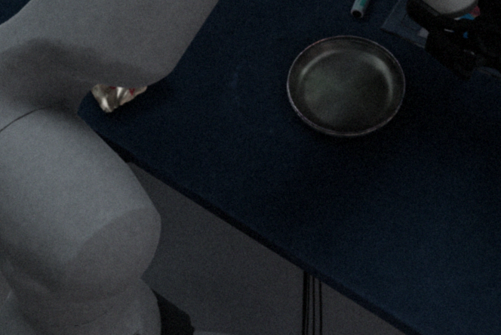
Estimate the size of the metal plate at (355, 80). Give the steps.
Actual size ~ 13.6 cm
Edges: (287, 85), (404, 85)
Size in the image = 404 - 287 = 117 px
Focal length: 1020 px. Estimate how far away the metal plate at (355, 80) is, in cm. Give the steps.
Depth = focal length * actual size / size in the image = 1020 * 13.6 / 117 = 118.6 cm
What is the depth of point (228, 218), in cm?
114.1
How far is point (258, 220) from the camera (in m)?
1.123
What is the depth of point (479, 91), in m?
1.194
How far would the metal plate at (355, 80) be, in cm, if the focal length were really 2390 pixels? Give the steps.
Depth = focal length * actual size / size in the image = 2390 * 13.6 / 117 = 277.8 cm
